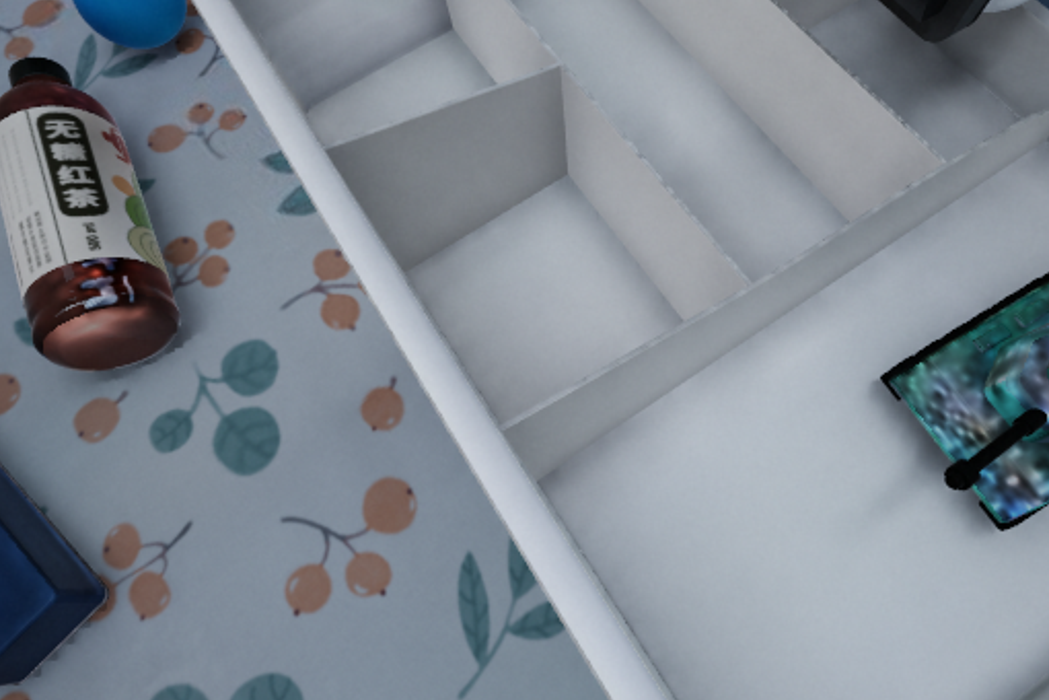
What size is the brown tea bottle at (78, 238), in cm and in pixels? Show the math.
True size ~ 17.1 cm
Edge pixels: (27, 76), (119, 368)
Apparent size = sqrt((119 - 27)**2 + (368 - 76)**2) = 306 px
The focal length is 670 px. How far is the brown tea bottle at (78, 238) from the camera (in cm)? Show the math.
Distance from the camera = focal length * true size / apparent size = 670 * 17.1 / 306 = 37.4 cm
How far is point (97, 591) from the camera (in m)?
0.321
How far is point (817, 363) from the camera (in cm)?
14.6
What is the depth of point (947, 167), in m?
0.123
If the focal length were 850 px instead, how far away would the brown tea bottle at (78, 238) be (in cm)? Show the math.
Distance from the camera = focal length * true size / apparent size = 850 * 17.1 / 306 = 47.5 cm
